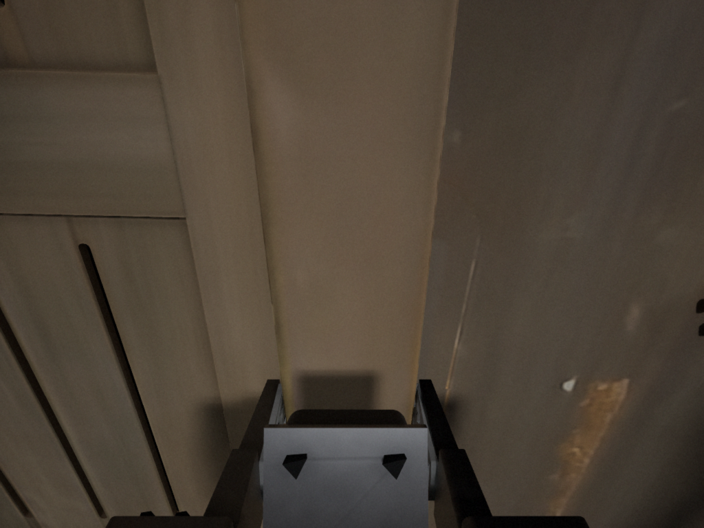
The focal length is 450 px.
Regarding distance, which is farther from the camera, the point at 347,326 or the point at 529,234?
the point at 529,234

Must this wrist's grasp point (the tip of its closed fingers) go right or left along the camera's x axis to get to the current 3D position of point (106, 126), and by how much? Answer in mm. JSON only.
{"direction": "left", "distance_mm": 99}

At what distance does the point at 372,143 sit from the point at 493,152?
0.118m

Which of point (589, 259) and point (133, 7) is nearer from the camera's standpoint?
point (133, 7)

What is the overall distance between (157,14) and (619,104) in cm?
19.0

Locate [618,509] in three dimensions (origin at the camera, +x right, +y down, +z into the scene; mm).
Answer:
(221, 204, 375)

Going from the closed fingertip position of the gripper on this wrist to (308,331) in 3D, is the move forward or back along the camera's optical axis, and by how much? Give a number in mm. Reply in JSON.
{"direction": "back", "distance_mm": 28}

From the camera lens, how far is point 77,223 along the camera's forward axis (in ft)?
0.700

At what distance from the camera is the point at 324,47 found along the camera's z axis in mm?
97

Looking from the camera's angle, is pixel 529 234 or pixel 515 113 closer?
pixel 515 113

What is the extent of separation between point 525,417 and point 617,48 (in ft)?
0.759

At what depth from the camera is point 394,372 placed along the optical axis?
0.150m

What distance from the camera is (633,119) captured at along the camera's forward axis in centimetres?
19.9

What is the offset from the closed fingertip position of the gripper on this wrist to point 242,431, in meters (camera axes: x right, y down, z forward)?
(-0.070, 0.058, 0.123)

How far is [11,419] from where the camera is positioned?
0.291 metres

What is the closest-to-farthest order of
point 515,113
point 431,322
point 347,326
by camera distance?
point 347,326 → point 515,113 → point 431,322

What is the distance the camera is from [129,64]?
175 millimetres

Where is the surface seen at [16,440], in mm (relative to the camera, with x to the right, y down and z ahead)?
(-225, 118, 303)

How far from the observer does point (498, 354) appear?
277mm

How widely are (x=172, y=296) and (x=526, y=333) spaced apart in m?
0.202

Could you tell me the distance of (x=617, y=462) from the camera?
33.9 cm

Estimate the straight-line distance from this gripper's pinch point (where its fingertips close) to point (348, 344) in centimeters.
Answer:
3.5

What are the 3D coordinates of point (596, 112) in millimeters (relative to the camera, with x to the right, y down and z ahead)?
(107, -66, 198)

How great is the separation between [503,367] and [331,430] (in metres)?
0.234

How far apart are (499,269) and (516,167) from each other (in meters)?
0.057

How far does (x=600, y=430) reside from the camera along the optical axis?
31.8cm

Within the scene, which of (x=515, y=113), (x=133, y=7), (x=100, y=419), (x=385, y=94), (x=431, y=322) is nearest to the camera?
(x=385, y=94)
